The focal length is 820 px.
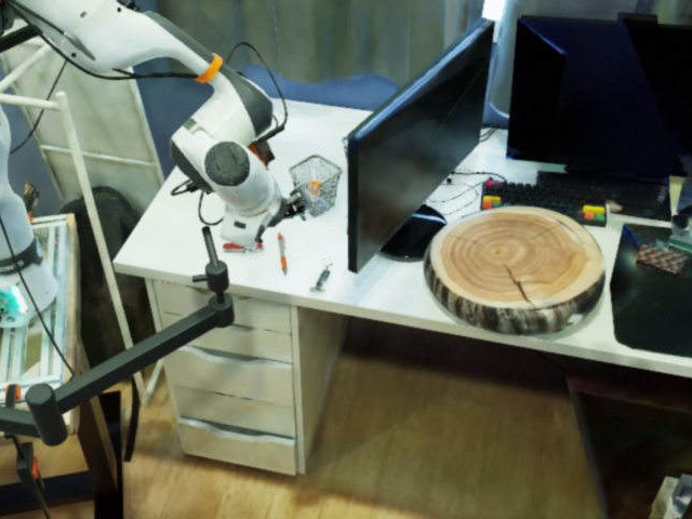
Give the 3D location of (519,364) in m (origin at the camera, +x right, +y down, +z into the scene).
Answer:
(0.545, 0.331, 2.584)

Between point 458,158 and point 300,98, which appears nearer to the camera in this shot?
point 458,158

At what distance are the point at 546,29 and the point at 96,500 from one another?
1560 mm

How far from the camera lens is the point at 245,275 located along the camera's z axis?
71.25 inches

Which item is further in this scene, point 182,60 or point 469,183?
point 469,183

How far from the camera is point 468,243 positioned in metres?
1.785

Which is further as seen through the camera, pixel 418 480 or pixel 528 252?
pixel 418 480

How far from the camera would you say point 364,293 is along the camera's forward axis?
177.2 centimetres

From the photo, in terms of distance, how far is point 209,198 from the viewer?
6.586 ft

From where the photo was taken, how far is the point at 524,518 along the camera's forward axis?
219.4cm

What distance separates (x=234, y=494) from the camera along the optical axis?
2.233 metres

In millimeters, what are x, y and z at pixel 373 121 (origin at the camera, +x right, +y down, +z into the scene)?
(50, -250, 1490)

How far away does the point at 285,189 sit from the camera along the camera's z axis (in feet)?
6.680

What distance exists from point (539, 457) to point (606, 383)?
285 millimetres

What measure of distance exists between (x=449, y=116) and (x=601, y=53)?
39.9cm

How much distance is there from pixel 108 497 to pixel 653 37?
1.689 meters

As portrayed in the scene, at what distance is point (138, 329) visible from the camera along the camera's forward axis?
8.102 feet

